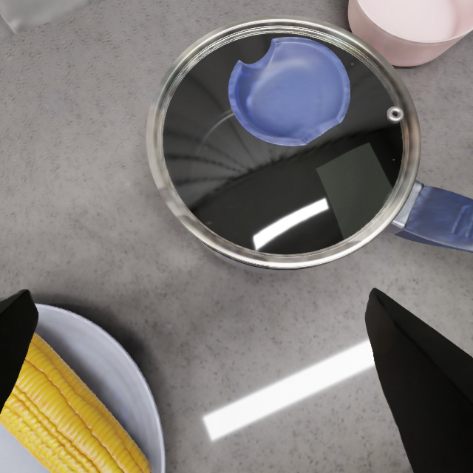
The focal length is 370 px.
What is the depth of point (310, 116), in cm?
19.4
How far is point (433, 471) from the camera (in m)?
0.069
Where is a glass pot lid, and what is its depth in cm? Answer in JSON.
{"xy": [293, 111], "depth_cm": 19.6}
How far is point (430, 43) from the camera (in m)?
0.293
